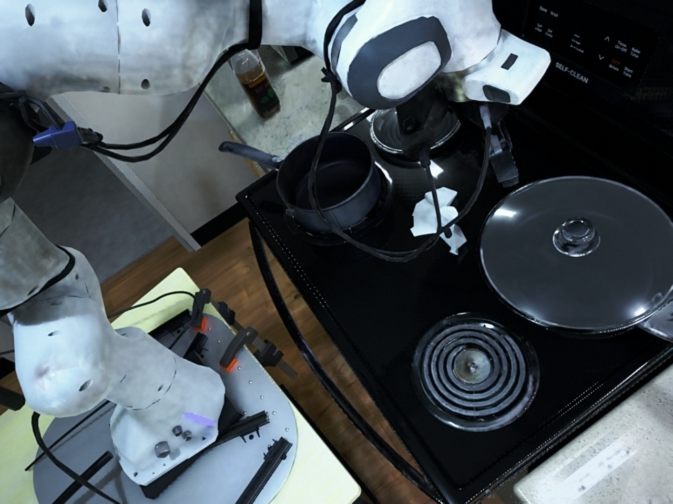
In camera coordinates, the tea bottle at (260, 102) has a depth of 130 cm.
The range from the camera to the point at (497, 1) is 90 cm.
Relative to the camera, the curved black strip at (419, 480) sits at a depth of 78 cm.
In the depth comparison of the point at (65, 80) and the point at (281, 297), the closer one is the point at (65, 80).
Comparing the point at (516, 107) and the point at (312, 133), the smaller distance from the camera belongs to the point at (516, 107).
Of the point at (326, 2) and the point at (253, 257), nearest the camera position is the point at (326, 2).
